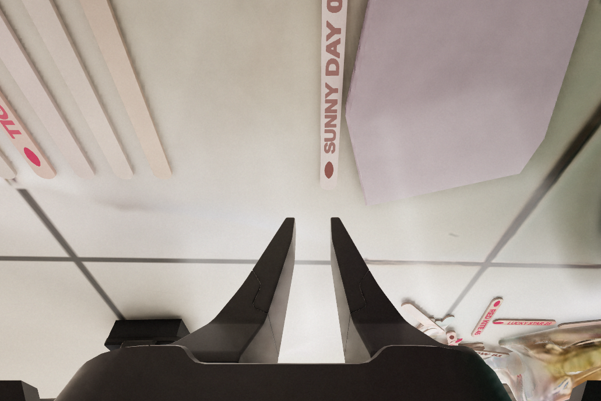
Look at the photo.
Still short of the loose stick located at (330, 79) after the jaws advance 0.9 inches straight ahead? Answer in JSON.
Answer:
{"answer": true}
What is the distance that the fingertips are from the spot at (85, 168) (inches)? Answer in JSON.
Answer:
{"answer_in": 4.9}
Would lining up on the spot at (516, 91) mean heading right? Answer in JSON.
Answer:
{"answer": true}
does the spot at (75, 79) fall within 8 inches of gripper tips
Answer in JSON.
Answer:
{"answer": true}
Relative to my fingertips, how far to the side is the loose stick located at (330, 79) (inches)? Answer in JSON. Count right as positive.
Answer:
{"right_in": 0.3}
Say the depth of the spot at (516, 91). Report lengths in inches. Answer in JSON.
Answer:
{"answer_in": 5.2}
